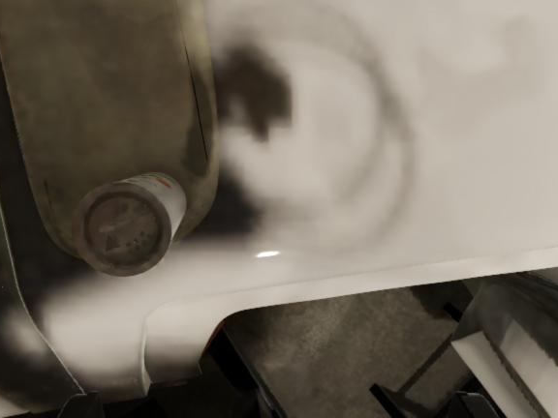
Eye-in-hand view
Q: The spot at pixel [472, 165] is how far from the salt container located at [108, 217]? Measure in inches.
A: Straight line: 10.0 inches.
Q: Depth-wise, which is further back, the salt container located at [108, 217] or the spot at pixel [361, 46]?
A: the spot at pixel [361, 46]
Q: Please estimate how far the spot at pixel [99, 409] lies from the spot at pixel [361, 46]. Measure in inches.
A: I'd say 9.9 inches.
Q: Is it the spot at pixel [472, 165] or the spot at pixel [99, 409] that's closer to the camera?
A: The spot at pixel [99, 409] is closest.
